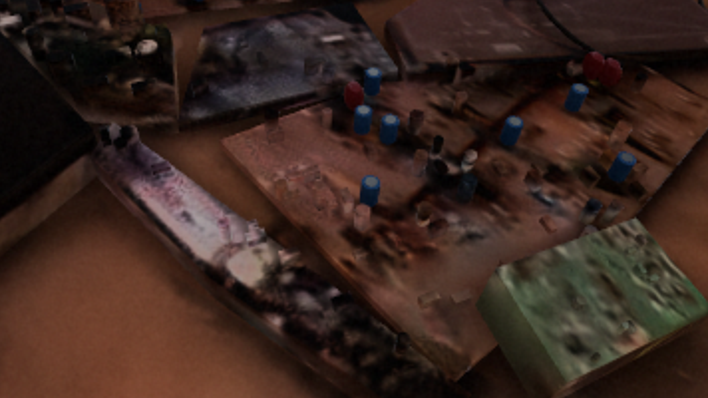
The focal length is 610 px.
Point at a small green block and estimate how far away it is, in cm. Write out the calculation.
Location: (555, 327)
Edges: (562, 245), (624, 364)
Apparent size = sqrt((624 - 562)**2 + (364 - 245)**2) = 134 px
Physical size ~ 3.7 cm
Depth = focal length * physical size / apparent size = 610 * 3.7 / 134 = 16.8 cm
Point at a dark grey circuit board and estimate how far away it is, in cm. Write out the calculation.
Location: (297, 50)
Edges: (189, 81), (375, 36)
Apparent size = sqrt((375 - 189)**2 + (81 - 36)**2) = 191 px
Physical size ~ 8.5 cm
Depth = focal length * physical size / apparent size = 610 * 8.5 / 191 = 27.1 cm
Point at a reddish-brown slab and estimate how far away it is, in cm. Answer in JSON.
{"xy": [492, 46], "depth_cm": 26.5}
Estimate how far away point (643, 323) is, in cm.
17.2
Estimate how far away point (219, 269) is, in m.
0.184
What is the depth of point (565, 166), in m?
0.230
